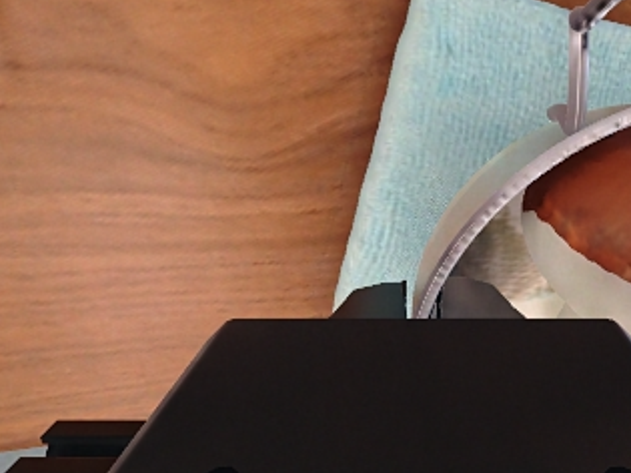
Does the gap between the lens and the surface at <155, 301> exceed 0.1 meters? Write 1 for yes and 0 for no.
1
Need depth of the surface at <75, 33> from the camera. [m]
0.121 meters
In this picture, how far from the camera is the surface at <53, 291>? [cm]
14.6 centimeters
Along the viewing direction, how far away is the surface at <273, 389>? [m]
0.026 meters
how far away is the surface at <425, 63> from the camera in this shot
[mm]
111 millimeters
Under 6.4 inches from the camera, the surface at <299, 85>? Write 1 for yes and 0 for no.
1
